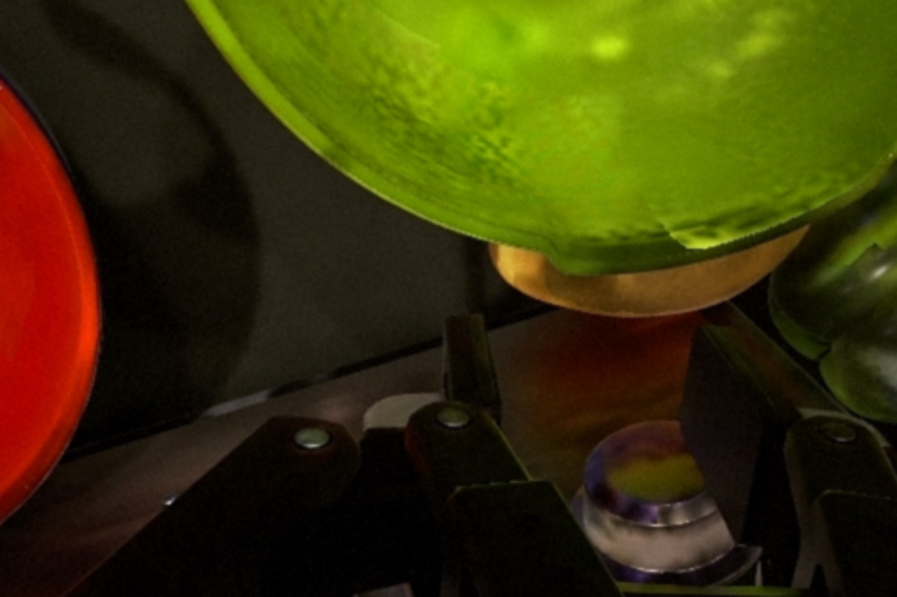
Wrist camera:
Q1. Left or right of the gripper: the point at 643,222?
A1. right

Q2. Left or right of the gripper: the point at 877,20?
A2. right

Q3. Compute the depth of the point at 643,222 in camera coordinates. No need to be exact.
A3. 0.20 m

Q4. Up or down relative to the camera picture to get the arm pointing at the point at 643,222?
A4. up

Q5. Measure how far the point at 877,20 sits above or below the gripper's centerline in the wrist view. No need to be exact.
A5. up by 0.05 m

Q6. Looking down the gripper's axis, how far ahead of the tips is the point at 877,20? No need to be exact.
A6. 0.06 m

